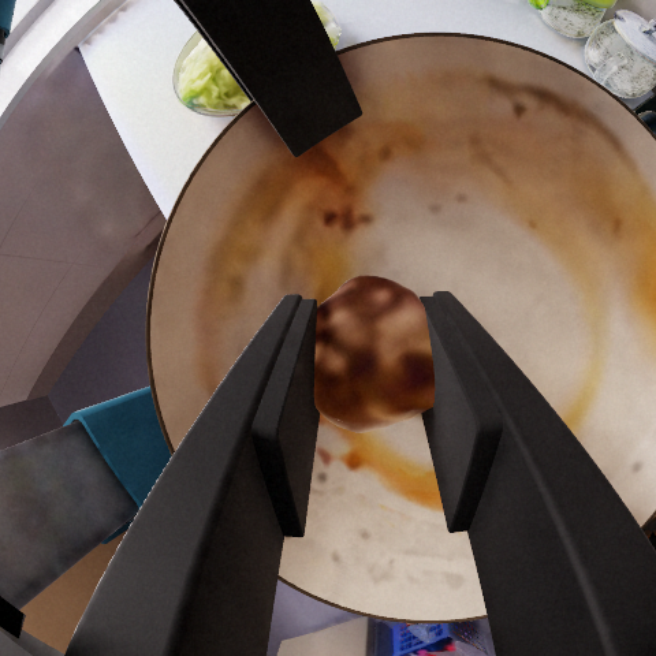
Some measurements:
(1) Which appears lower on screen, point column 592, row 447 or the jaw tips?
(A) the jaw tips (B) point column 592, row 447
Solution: (B) point column 592, row 447
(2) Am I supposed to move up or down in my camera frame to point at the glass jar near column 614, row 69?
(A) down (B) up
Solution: (B) up
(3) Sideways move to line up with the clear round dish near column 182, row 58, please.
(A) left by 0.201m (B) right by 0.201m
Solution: (A) left by 0.201m
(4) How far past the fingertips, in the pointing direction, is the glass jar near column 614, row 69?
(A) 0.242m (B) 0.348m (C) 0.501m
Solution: (A) 0.242m
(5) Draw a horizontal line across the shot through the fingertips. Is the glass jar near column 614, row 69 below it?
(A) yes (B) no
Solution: (B) no
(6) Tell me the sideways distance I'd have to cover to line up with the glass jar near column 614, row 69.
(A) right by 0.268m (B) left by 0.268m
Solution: (A) right by 0.268m
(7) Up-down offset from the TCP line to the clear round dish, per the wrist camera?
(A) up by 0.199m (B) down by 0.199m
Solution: (A) up by 0.199m
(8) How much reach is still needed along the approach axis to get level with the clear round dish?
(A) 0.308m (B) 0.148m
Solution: (A) 0.308m
